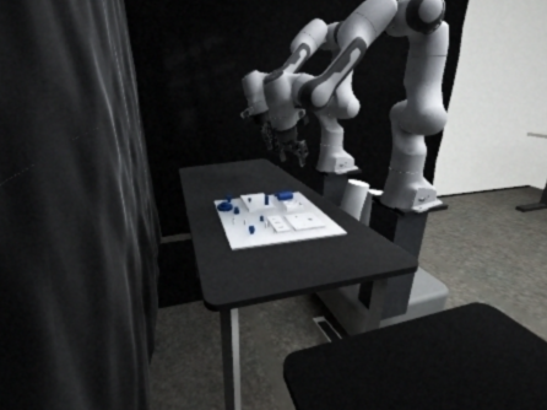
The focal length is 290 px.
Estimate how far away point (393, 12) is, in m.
0.88
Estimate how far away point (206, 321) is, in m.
1.58
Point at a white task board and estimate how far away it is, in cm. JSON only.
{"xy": [315, 225], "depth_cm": 97.6}
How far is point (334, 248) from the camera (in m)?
0.87
